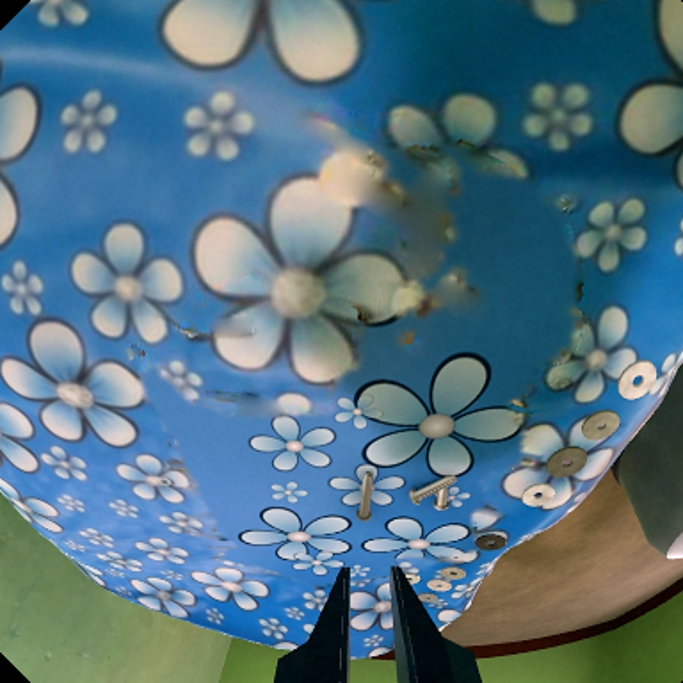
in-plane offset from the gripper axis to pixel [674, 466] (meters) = right: 0.335, down: 0.089
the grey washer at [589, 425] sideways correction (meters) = right: 0.090
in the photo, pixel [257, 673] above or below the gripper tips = below
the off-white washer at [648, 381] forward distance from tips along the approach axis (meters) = 0.019
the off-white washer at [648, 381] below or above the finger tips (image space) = above
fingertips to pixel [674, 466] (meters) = 0.367
